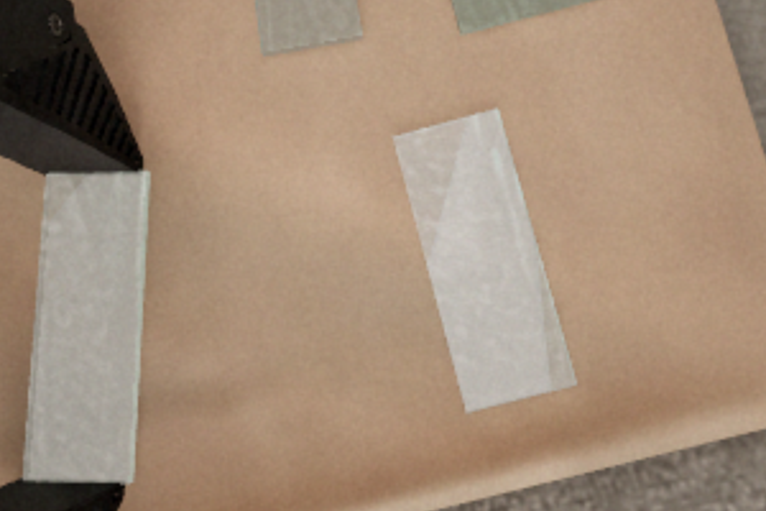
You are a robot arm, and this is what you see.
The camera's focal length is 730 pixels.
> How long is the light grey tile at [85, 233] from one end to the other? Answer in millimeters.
Around 78 mm long.
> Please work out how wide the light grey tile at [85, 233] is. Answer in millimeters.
Best guess: 29 mm.
